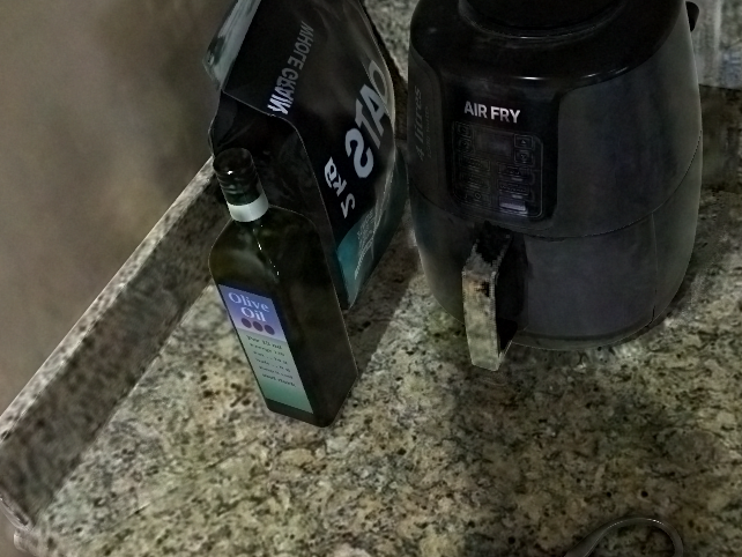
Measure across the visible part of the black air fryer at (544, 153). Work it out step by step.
True span ≈ 26.8 cm
Opposite edges: (408, 153), (702, 153)
Span in the image = 702 − 408 = 294 px
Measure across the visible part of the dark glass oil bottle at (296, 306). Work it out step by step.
True span ≈ 9.5 cm
Opposite edges: (234, 329), (336, 293)
Span in the image = √((336 − 234)² + (329 − 293)²) = 108 px
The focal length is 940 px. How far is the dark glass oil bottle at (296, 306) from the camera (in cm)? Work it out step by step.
Depth = focal length × true span / span in the image = 940 × 9.5 / 108 = 82.7 cm
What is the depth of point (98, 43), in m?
0.870
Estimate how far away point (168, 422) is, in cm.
93.3
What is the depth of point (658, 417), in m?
0.859
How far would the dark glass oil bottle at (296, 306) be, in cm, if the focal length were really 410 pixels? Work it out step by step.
Depth = focal length × true span / span in the image = 410 × 9.5 / 108 = 36.1 cm
